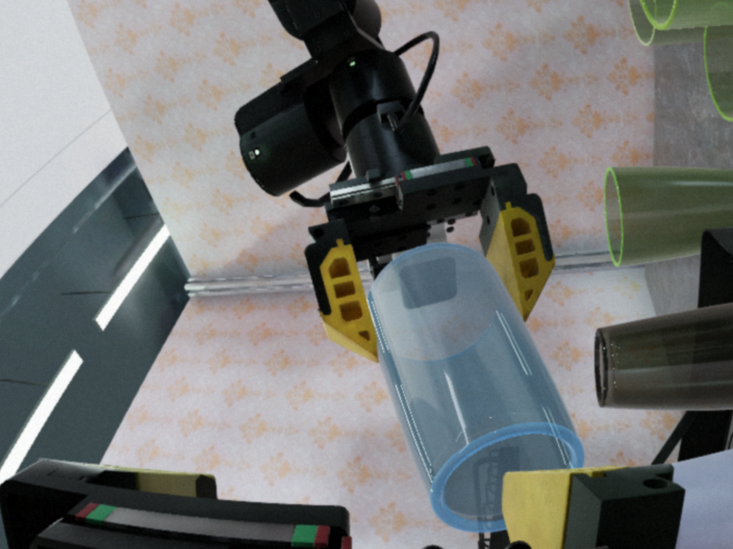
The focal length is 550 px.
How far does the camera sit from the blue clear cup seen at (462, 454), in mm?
The depth is 188 millimeters.
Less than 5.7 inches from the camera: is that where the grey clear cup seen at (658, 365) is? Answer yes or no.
no
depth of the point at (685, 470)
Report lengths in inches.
8.4 inches from the camera.
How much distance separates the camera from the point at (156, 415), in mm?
Its depth is about 922 millimeters.
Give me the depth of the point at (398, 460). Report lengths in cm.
The point at (398, 460) sits about 75.5 centimeters away.
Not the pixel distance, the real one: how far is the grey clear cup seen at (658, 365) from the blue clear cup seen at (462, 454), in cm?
Around 22.1 centimeters, point to point.
